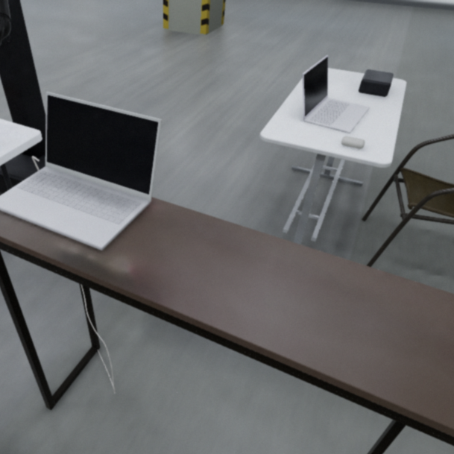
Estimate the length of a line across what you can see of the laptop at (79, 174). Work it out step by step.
Real size: about 36.6 cm
Opposite edges: (57, 233), (107, 106)
Size in the image = sqrt((107 - 57)^2 + (233 - 106)^2) = 136 px
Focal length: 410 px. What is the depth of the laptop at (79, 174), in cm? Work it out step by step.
Distance = focal length * real size / size in the image = 410 * 36.6 / 136 = 110.3 cm
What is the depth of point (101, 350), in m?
1.896
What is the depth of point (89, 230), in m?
1.025
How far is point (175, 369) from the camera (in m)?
1.822
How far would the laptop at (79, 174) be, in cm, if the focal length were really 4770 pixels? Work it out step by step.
Distance = focal length * real size / size in the image = 4770 * 36.6 / 136 = 1283.7 cm
